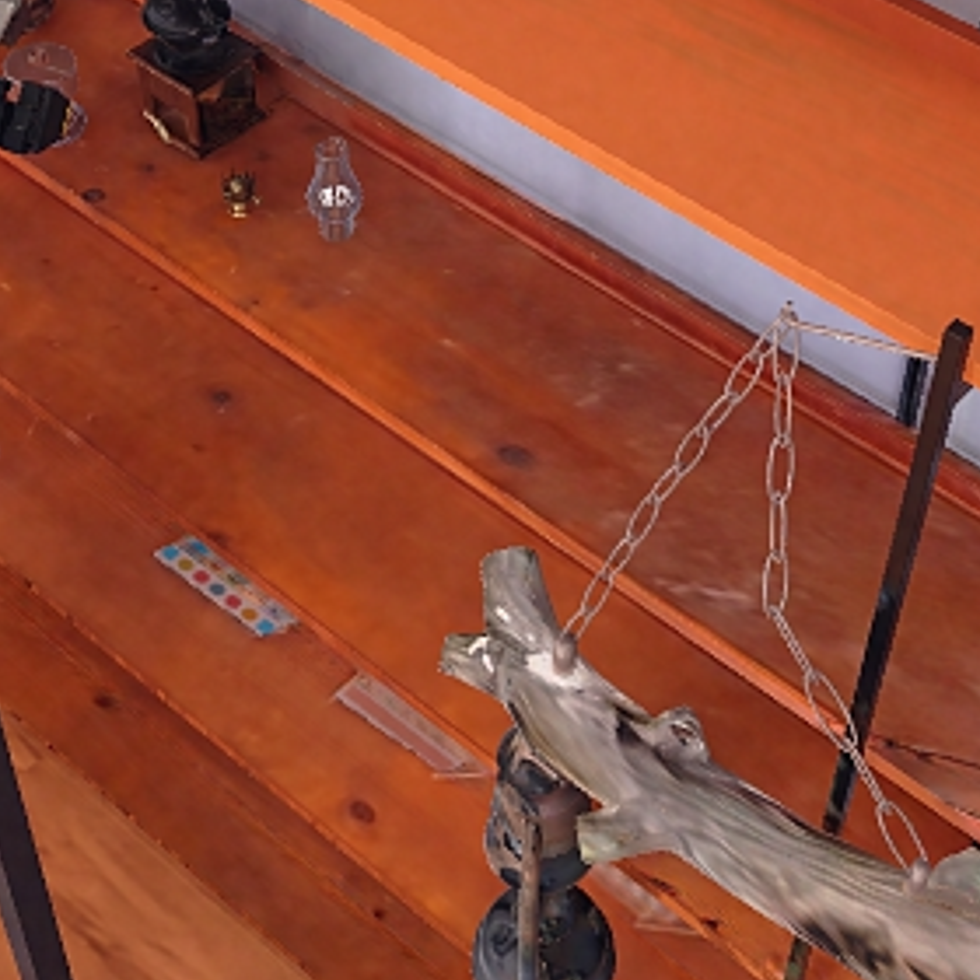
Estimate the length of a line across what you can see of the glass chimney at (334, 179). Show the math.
Actual size: about 9.6 cm
Edges: (334, 140), (334, 240)
Apparent size = 240 - 140 = 100 px
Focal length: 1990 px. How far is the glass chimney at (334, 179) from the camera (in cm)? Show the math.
Distance from the camera = focal length * actual size / apparent size = 1990 * 9.6 / 100 = 191.0 cm
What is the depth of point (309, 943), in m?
2.636
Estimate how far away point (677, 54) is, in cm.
141.9
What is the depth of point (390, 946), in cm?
263.7
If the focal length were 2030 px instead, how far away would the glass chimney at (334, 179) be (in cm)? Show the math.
Distance from the camera = focal length * actual size / apparent size = 2030 * 9.6 / 100 = 194.9 cm
